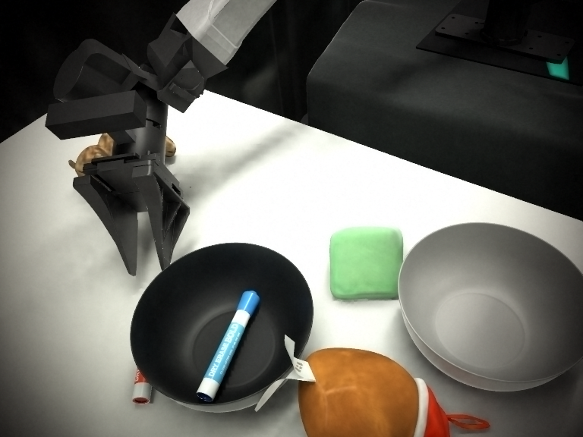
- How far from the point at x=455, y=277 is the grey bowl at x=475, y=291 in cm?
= 2.5
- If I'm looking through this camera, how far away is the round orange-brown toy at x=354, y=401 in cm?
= 37.1
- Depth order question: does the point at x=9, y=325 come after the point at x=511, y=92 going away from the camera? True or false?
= false
